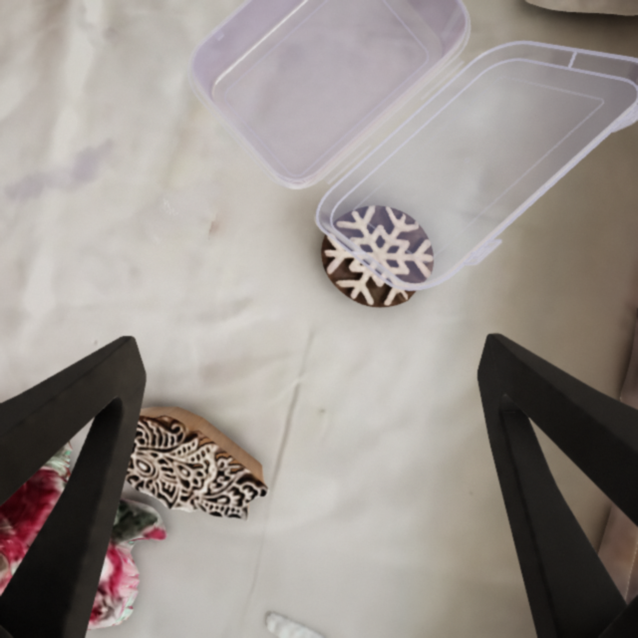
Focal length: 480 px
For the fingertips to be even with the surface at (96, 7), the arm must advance 24.3 centimetres.
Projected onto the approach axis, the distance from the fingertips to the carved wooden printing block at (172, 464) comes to 6.8 centimetres.
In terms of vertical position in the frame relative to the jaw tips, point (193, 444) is further down.
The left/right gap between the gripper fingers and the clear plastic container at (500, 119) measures 8.7 centimetres right.
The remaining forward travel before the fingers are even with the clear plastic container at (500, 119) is 14.6 centimetres.
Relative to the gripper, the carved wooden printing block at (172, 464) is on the left.
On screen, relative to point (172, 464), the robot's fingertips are higher.
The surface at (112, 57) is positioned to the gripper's left.
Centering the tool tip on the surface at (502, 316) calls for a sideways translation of 11.5 centimetres right.
